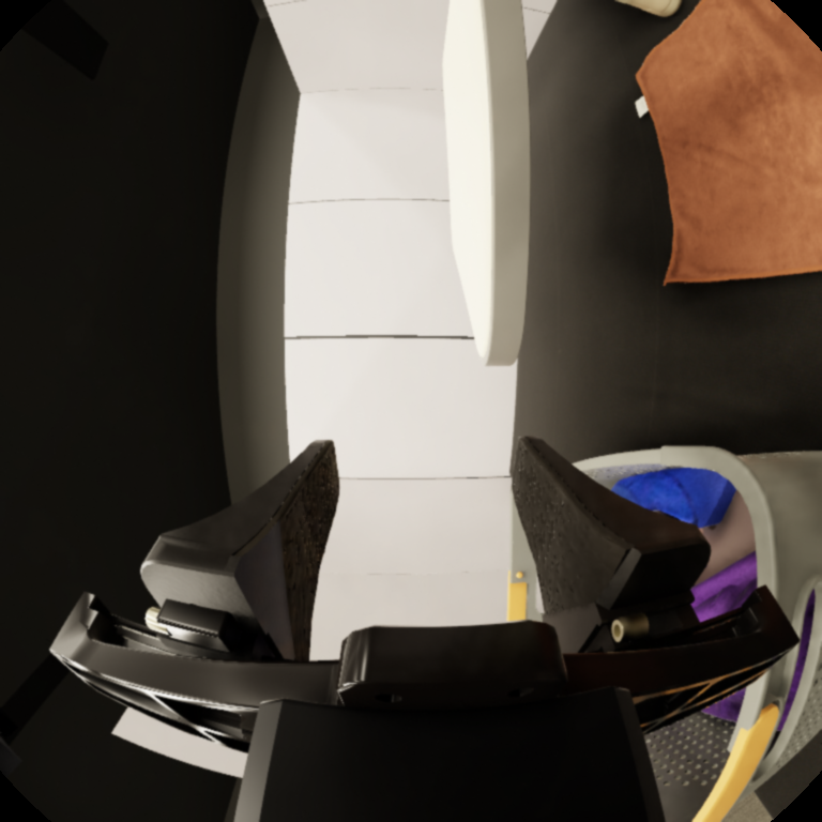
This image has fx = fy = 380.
L/R offset from the fingertips to the spot at pixel (515, 246): right by 1.4 inches
remaining end effector advance to the box lid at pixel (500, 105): 1.6 inches
the box lid horizontal offset from tool tip: right by 1.1 inches
gripper approach distance the spot at pixel (655, 435): 10.1 inches
